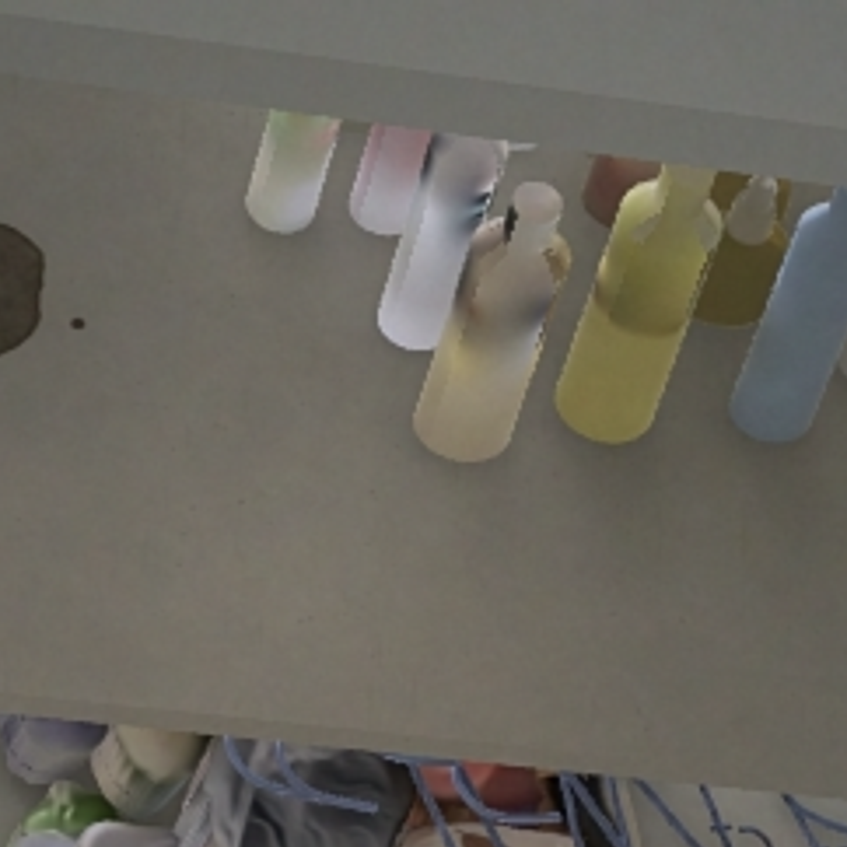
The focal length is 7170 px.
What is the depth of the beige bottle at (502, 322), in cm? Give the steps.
Actual size ~ 5.5 cm
Edge pixels: (451, 305), (545, 337)
Apparent size = sqrt((545 - 451)**2 + (337 - 305)**2) = 99 px
Distance from the camera = focal length * actual size / apparent size = 7170 * 5.5 / 99 = 398.3 cm
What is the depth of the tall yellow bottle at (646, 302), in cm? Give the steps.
Actual size ~ 5.7 cm
Edge pixels: (593, 283), (689, 317)
Apparent size = sqrt((689 - 593)**2 + (317 - 283)**2) = 102 px
Distance from the camera = focal length * actual size / apparent size = 7170 * 5.7 / 102 = 400.7 cm
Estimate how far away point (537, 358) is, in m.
3.997
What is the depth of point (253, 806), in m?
4.328
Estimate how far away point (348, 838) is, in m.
4.336
